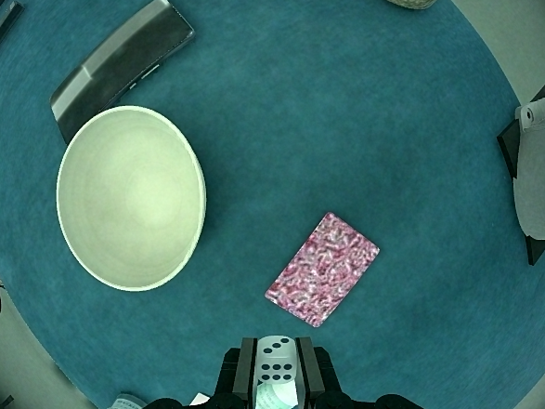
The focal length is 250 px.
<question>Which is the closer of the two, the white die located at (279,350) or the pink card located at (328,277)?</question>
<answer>white die</answer>
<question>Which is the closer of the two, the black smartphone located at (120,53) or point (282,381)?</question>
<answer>point (282,381)</answer>
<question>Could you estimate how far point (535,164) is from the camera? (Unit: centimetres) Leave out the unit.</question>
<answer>14.9</answer>
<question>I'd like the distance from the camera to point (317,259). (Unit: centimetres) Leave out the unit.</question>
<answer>18.7</answer>
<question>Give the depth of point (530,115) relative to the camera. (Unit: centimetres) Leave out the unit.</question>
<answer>16.4</answer>
